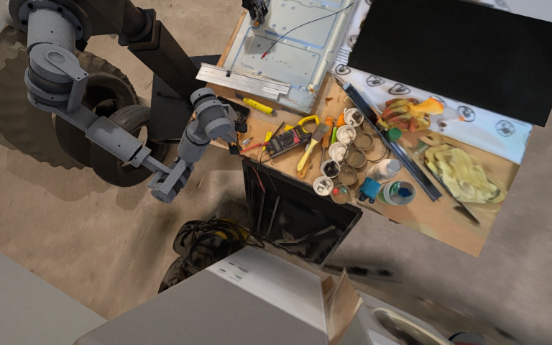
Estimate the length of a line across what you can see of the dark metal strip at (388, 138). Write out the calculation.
Physical size ~ 54.7 cm
Edge pixels: (344, 84), (437, 198)
Size in pixels = sqrt((437 - 344)**2 + (198 - 84)**2) = 147 px
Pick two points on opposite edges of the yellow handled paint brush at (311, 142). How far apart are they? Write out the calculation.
Physical size ~ 19.0 cm
Edge pixels: (298, 164), (325, 123)
Size in pixels = sqrt((325 - 298)**2 + (164 - 123)**2) = 49 px
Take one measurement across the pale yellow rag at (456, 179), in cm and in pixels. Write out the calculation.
Physical size ~ 13.3 cm
Edge pixels: (446, 189), (475, 164)
Size in pixels = sqrt((475 - 446)**2 + (189 - 164)**2) = 38 px
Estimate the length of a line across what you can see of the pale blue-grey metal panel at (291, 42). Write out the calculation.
Physical size ~ 42.8 cm
Edge pixels: (242, 23), (332, 58)
Size in pixels = sqrt((332 - 242)**2 + (58 - 23)**2) = 97 px
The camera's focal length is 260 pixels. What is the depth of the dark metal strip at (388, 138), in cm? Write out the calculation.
Distance from the camera = focal length * physical size / size in pixels = 260 * 54.7 / 147 = 96.7 cm
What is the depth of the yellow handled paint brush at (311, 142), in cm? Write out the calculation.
Distance from the camera = focal length * physical size / size in pixels = 260 * 19.0 / 49 = 100.8 cm
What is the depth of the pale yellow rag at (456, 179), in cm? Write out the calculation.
Distance from the camera = focal length * physical size / size in pixels = 260 * 13.3 / 38 = 91.0 cm
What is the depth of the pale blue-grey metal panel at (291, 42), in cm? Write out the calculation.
Distance from the camera = focal length * physical size / size in pixels = 260 * 42.8 / 97 = 114.7 cm
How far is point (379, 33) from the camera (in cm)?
106.7
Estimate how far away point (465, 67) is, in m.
1.00
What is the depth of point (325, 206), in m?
1.23
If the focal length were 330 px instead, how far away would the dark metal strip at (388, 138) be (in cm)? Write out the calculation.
Distance from the camera = focal length * physical size / size in pixels = 330 * 54.7 / 147 = 122.8 cm
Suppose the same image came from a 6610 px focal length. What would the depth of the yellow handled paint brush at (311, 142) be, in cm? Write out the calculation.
Distance from the camera = focal length * physical size / size in pixels = 6610 * 19.0 / 49 = 2563.1 cm
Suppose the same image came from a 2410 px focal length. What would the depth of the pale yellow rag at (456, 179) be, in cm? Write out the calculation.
Distance from the camera = focal length * physical size / size in pixels = 2410 * 13.3 / 38 = 843.5 cm
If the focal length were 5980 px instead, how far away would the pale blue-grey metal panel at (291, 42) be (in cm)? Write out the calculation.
Distance from the camera = focal length * physical size / size in pixels = 5980 * 42.8 / 97 = 2638.6 cm
